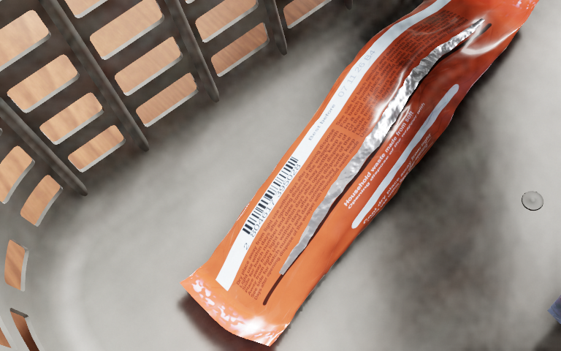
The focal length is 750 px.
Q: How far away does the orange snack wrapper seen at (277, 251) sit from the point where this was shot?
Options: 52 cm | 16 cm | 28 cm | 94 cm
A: 28 cm
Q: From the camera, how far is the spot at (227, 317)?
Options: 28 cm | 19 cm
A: 28 cm
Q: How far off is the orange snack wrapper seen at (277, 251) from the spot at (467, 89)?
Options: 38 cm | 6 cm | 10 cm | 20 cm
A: 10 cm
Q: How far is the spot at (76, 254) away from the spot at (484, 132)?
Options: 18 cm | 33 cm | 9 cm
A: 18 cm
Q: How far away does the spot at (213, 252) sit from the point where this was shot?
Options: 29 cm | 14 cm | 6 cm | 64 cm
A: 29 cm
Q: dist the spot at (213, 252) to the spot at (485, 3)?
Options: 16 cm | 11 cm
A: 16 cm
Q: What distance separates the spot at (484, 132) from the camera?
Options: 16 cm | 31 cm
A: 31 cm
